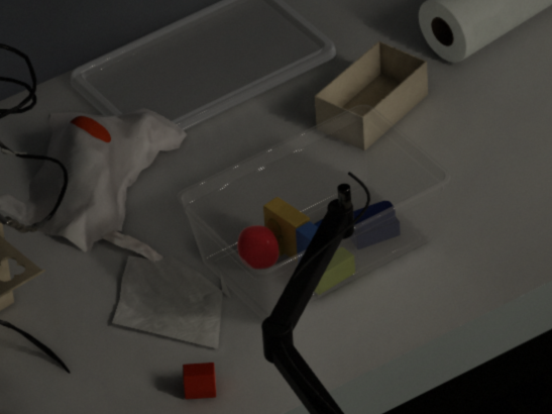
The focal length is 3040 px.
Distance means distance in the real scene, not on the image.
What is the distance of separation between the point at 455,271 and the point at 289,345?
63.8 cm

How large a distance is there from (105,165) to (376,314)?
0.450 meters

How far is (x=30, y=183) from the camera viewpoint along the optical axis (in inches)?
164.47

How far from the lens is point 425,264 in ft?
13.154

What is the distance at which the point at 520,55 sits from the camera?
4.330 meters

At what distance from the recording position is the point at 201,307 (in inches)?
156.11

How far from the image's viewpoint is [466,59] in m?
4.330

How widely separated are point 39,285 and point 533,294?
0.649 metres

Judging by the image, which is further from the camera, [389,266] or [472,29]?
[472,29]

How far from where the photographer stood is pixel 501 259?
4.008 m

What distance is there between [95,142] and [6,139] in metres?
0.171

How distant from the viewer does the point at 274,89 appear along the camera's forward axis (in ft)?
14.117

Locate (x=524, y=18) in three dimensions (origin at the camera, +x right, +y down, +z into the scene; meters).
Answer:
(0.353, -0.268, 4.340)

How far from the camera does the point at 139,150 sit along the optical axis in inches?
164.56

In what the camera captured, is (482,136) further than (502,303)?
Yes

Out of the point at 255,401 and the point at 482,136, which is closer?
the point at 255,401

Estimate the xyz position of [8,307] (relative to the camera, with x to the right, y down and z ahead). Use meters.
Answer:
(-0.351, 0.132, 3.991)
